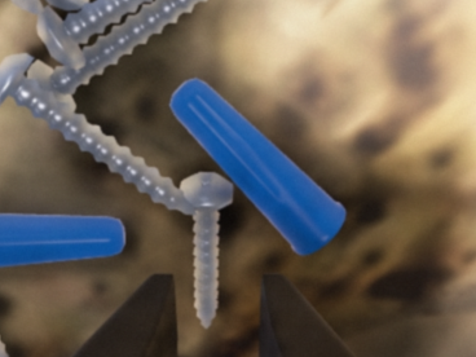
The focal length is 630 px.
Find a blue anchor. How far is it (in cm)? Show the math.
Position in the image: (214, 127)
Endpoints: (177, 88), (330, 240)
Size in pixels = √((330 - 177)² + (240 - 88)²) = 216 px
Physical size ≈ 2.9 cm
Depth = focal length × physical size / size in pixels = 630 × 2.9 / 216 = 8.5 cm
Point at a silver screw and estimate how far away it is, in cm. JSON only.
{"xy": [206, 241], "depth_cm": 9.1}
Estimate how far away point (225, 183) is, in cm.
8.7
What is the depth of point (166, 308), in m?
0.072
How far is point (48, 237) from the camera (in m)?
0.089
